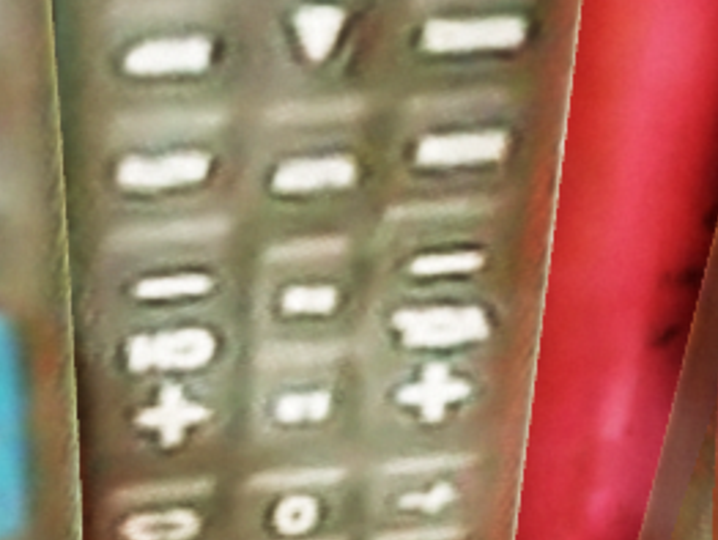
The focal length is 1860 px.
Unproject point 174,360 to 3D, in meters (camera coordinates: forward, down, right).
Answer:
(0.158, 0.008, -0.016)

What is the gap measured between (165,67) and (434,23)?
2.1 cm

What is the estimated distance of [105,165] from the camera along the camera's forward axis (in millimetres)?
146

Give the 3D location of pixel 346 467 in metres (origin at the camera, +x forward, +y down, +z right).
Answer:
(0.169, 0.018, -0.001)

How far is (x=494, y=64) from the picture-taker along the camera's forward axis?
0.147 meters

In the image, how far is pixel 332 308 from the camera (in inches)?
6.24

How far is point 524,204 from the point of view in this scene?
15.6 cm

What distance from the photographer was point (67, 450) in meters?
0.161

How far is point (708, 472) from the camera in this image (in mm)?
182

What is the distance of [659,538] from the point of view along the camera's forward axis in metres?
0.191

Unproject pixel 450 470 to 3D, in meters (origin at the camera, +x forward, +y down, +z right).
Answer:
(0.172, 0.018, 0.008)

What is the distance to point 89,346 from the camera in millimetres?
156

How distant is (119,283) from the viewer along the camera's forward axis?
0.153 meters
